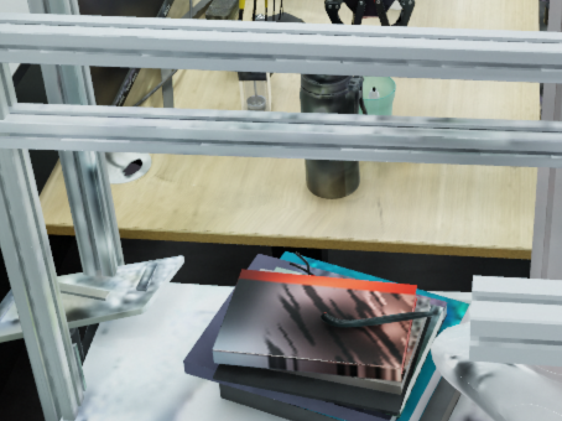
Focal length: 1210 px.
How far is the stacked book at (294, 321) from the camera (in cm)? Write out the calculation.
Physical size ≈ 22.8 cm
Endpoints: (225, 315), (410, 333)
Apparent size = sqrt((410 - 225)^2 + (333 - 315)^2) = 186 px
Distance from the camera = focal length * physical size / apparent size = 1210 * 22.8 / 186 = 148.3 cm
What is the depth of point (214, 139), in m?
1.272
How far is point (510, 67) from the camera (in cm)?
120.5
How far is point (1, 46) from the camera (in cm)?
123.4
